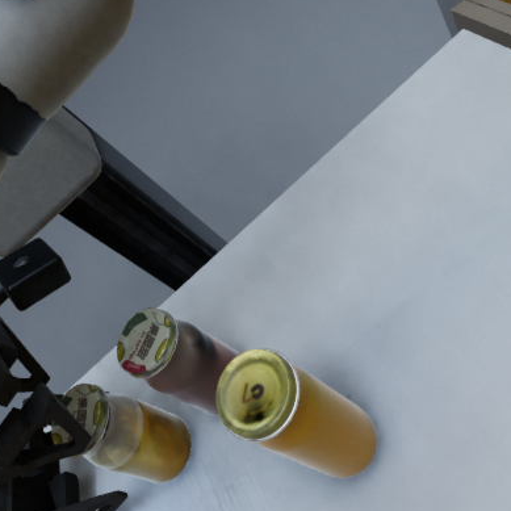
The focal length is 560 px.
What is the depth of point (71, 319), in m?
1.94
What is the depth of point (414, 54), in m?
1.58
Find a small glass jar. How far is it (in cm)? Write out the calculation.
Position in the image: (139, 442)
Opposite edges: (130, 475), (153, 406)
Span in pixels = sqrt((153 - 130)**2 + (475 - 406)**2) = 73 px
True span ~ 6.1 cm
Depth = focal length * true span / span in pixels = 560 * 6.1 / 73 = 46.8 cm
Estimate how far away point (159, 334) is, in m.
0.45
